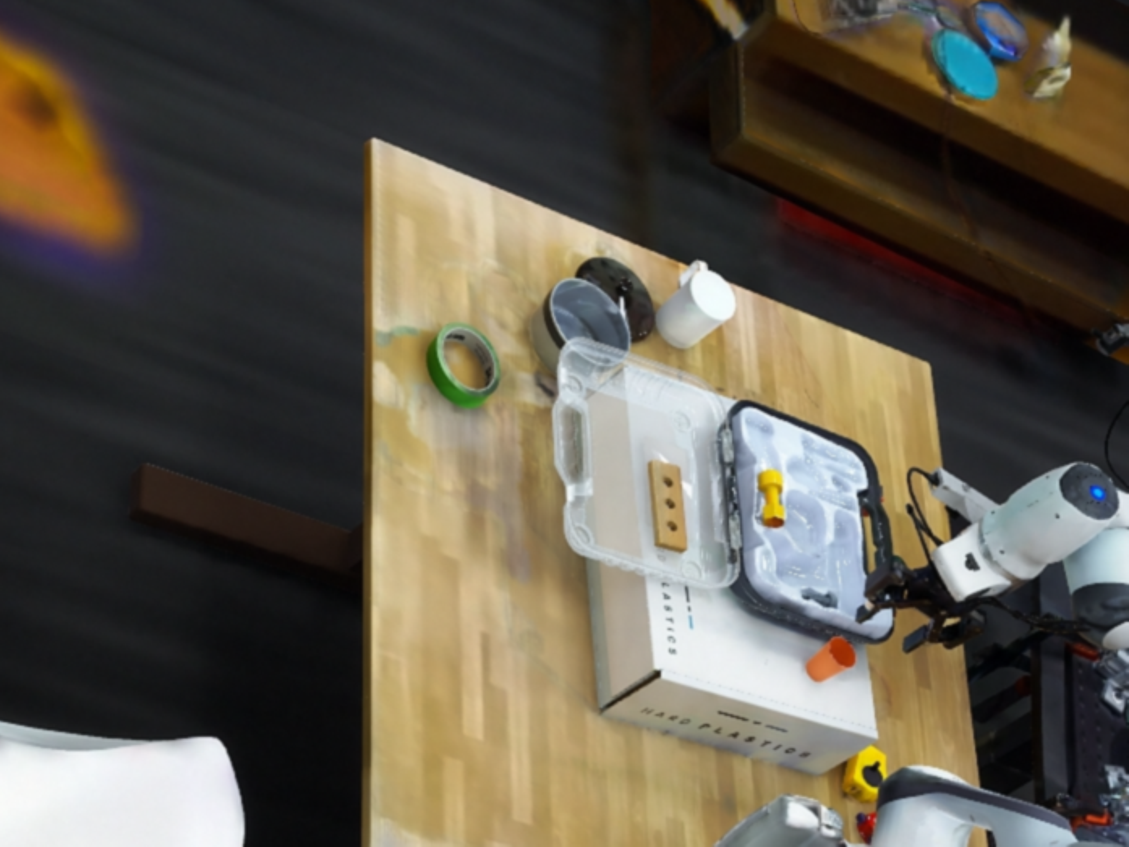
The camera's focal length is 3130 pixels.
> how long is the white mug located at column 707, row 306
0.11 m
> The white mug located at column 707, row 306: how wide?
0.07 m
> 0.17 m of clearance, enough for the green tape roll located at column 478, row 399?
yes
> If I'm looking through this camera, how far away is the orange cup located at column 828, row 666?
3.65 m
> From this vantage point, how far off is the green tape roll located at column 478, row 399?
3.72 m
